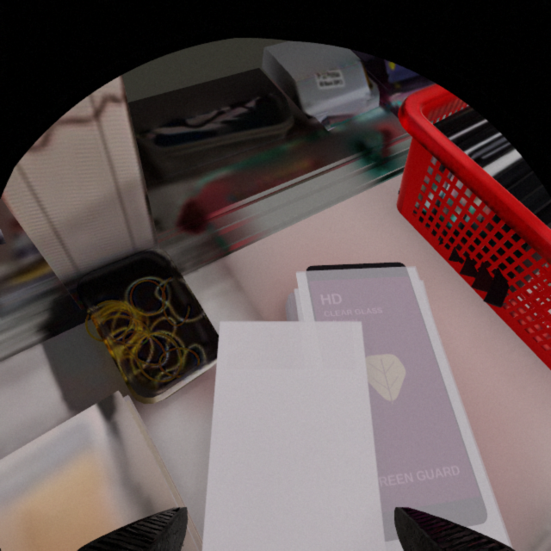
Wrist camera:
If we only count the gripper's forward direction, how far is the black tray located at [118, 284] from the fingertips? Measure in centimetres.
=> 6.7 centimeters
how much further forward from the gripper tips to the red basket located at [426, 144]
Measure in centimetres.
=> 6.8 centimeters
Fingertips to the spot at [170, 366]: how far? Measure in centimetres.
=> 10.5 centimeters
Estimate the sideways and vertical offset of the black tray located at [118, 284] from the gripper's line of sight. Measure in centimetres.
=> 11.6 centimeters left, then 10.9 centimeters up
Please say if the red basket located at [426, 144] is on the left or right of the tool.
=> right
